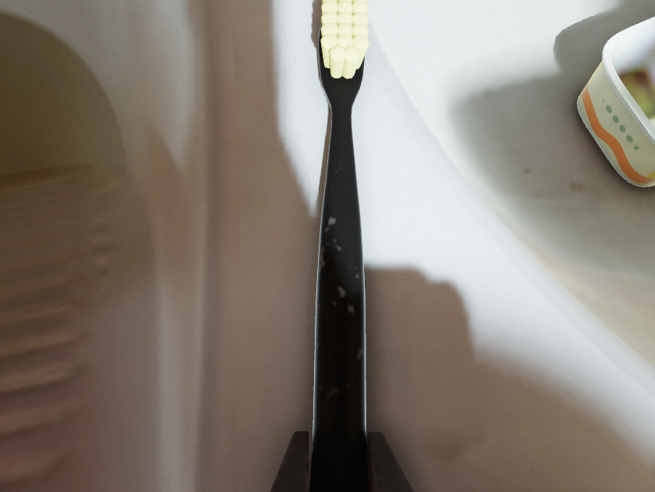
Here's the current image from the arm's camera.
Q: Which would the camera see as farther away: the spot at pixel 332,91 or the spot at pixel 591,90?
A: the spot at pixel 591,90
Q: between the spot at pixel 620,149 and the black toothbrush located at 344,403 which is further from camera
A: the spot at pixel 620,149
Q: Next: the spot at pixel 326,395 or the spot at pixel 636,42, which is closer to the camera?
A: the spot at pixel 326,395
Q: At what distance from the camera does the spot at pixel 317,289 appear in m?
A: about 0.109 m
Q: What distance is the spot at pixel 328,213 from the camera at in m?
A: about 0.113 m
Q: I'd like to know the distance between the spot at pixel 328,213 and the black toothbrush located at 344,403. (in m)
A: about 0.045 m
